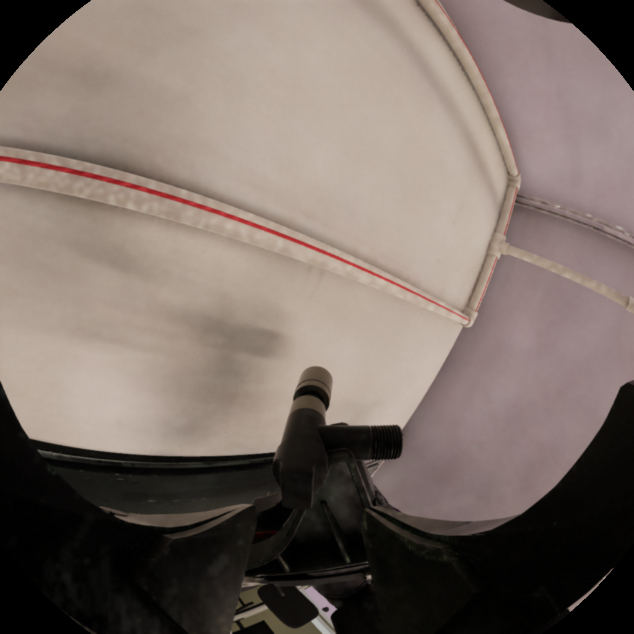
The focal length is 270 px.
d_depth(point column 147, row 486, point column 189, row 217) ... 8.0 centimeters.
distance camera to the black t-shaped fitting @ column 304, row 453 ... 10.8 centimeters.
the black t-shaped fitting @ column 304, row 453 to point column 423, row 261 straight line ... 32.9 centimeters.
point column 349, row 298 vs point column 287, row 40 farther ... Point column 349, row 298.
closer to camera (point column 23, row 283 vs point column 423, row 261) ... Point column 23, row 283.
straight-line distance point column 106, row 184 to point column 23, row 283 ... 9.5 centimeters.
